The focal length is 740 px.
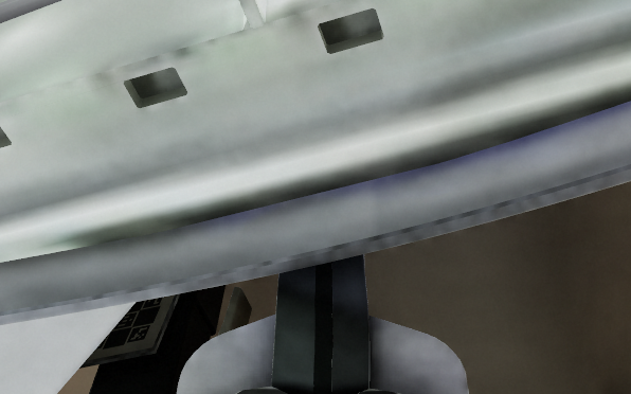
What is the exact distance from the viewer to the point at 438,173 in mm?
97

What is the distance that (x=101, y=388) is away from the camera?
599mm

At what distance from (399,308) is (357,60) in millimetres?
1237

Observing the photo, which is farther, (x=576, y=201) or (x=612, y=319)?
(x=612, y=319)

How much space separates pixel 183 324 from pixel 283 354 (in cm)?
55.8

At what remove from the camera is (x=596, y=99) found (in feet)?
0.301

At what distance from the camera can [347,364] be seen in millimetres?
88

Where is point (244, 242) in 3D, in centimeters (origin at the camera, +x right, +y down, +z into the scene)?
(-1.0, 0.6, 10.1)

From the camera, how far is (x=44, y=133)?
0.327 ft

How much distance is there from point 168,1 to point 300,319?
0.156ft

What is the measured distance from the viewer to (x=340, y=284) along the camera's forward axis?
9.8 centimetres

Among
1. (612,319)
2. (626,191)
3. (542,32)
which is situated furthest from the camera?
(612,319)

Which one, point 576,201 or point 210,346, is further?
point 576,201

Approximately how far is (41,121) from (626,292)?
51.54 inches

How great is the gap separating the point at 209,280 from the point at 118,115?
0.024 metres

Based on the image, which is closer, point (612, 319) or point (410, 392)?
point (410, 392)

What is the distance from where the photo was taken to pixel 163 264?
102mm

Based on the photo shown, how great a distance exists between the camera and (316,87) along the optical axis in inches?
3.66

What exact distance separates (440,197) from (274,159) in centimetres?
2.3

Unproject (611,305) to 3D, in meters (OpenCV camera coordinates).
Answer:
(0.519, 0.190, 1.280)

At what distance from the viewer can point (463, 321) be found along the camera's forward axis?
131.4cm

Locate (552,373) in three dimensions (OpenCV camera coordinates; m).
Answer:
(0.449, 0.334, 1.387)

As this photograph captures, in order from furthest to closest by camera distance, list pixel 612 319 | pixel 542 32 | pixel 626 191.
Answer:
pixel 612 319
pixel 626 191
pixel 542 32
